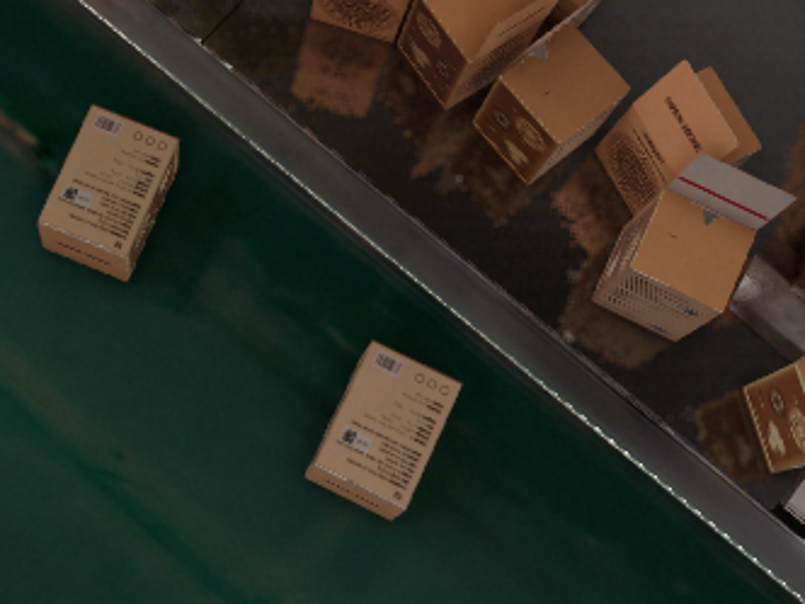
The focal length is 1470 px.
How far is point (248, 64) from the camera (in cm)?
122.3
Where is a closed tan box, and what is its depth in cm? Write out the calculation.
Location: (369, 454)
Endpoints: (351, 499), (417, 361)
Size in pixels = √((417 - 351)² + (499 - 361)²) = 153 px
Real size ≈ 11.6 cm
Distance from the camera = focal length · real size / size in pixels = 1470 · 11.6 / 153 = 111.5 cm
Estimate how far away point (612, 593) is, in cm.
111.4
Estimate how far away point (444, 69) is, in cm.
116.7
